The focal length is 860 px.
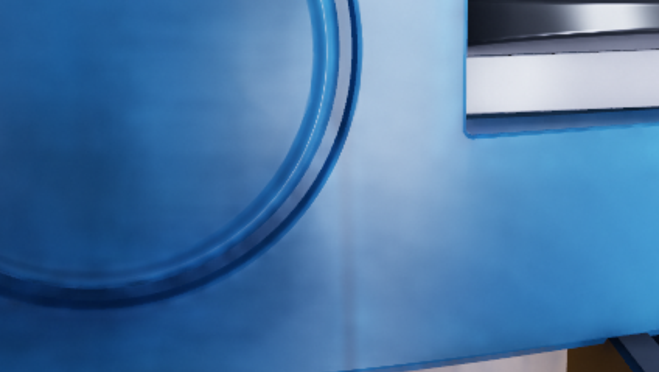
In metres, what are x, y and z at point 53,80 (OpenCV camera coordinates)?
(-0.033, -0.013, 0.106)

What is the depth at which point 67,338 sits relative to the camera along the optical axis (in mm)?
114

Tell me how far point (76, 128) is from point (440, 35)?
0.05m

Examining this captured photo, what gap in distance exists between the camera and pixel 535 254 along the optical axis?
0.12 m

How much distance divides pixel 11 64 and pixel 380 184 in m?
0.05

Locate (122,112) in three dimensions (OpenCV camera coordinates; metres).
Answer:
(-0.026, -0.009, 0.108)

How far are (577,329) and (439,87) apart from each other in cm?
4.3

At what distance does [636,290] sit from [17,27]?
0.303 ft

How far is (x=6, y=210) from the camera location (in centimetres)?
10.9

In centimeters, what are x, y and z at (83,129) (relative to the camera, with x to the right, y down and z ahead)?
(-3.0, -0.7, 10.8)

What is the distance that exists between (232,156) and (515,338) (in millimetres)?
49

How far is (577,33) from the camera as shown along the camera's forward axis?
0.381 feet

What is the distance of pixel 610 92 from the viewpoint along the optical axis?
12.5cm

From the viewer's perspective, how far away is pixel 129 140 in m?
0.11

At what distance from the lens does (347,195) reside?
0.377ft

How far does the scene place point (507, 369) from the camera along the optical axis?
0.20m

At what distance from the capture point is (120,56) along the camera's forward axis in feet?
0.35
